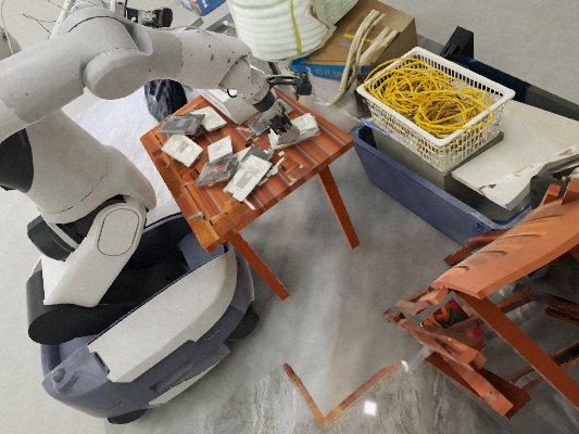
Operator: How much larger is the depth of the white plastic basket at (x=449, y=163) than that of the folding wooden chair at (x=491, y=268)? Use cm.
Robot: About 53.9 cm.
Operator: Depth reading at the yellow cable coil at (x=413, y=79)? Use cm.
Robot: About 118.8 cm.
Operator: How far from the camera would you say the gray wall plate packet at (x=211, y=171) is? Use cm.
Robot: About 106.6 cm.
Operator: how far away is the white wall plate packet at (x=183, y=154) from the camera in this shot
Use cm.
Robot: About 116.4 cm.
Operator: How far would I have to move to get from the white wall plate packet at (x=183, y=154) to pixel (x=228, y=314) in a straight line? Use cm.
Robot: About 51.2 cm.
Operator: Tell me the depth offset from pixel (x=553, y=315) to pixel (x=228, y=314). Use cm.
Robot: About 30.0 cm.
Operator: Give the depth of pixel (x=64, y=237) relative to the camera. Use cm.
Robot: About 100.9 cm.
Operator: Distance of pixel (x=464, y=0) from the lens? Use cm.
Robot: About 203.5 cm.
